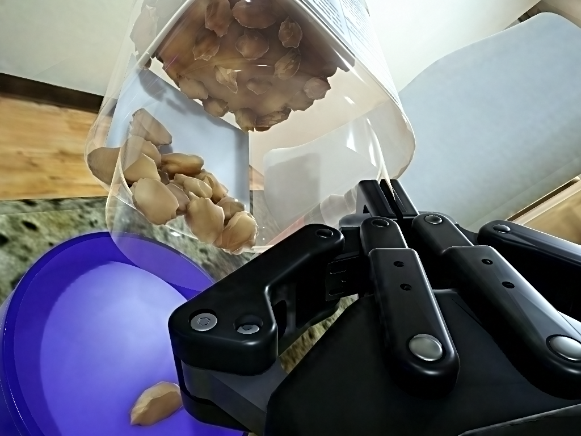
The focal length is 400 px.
Taking depth into account, the point at column 442, row 389 and the point at column 399, row 265 are 3.3cm apart.
The z-distance from the camera to the point at column 416, row 248 is 12.6cm.
In the comparison between the point at column 442, row 389 and the point at column 143, row 403, the closer to the camera is the point at column 442, row 389.
